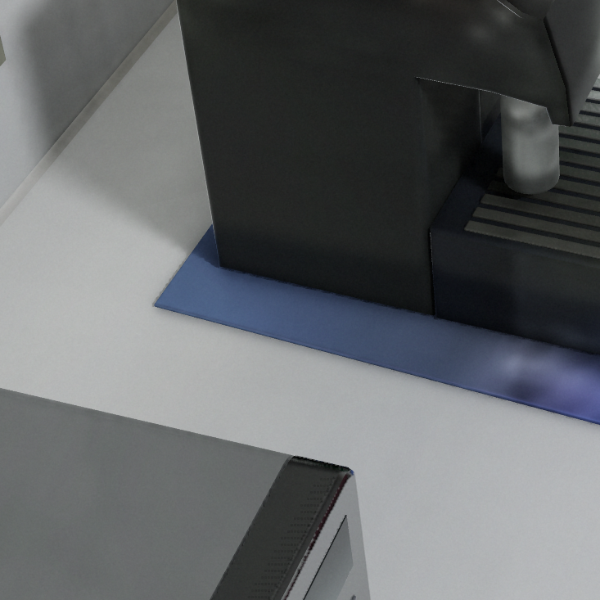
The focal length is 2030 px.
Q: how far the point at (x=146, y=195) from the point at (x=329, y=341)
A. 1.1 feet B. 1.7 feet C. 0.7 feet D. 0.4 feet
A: C
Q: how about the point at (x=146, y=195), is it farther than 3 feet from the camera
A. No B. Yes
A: B
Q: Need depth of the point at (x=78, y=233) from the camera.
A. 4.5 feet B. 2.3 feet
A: A
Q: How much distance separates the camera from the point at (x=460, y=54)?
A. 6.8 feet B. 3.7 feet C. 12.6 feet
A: B
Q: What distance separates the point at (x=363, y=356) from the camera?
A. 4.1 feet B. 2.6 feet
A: A
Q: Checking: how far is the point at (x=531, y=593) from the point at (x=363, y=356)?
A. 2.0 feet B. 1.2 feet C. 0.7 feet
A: C
